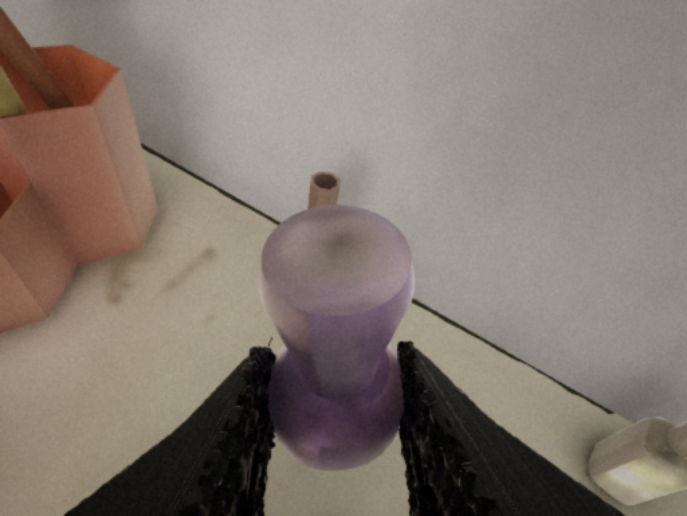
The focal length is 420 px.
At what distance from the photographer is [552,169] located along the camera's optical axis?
0.150 meters

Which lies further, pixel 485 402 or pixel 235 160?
pixel 235 160

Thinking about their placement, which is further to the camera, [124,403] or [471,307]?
[471,307]

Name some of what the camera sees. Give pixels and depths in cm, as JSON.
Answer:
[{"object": "brown pencil", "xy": [38, 79], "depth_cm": 18.0}, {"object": "nail polish bottle", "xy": [644, 452], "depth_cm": 15.7}]

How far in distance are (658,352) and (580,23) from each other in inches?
5.23

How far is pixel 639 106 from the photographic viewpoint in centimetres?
12.5

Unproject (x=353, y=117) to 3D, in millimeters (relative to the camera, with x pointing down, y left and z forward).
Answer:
(-60, -4, 182)

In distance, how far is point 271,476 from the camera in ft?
0.546

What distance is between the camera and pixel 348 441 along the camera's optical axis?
87mm

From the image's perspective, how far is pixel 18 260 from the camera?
171 mm

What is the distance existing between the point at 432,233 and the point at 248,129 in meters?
0.110

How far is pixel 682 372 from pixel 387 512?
0.133 meters

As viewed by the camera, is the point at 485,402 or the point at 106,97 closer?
the point at 106,97

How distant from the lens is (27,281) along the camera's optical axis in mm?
178

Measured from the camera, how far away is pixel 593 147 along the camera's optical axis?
0.454 feet

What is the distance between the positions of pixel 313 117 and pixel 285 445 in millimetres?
144

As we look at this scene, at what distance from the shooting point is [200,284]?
0.220 meters

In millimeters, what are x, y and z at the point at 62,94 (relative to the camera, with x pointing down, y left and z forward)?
(-73, 126, 189)
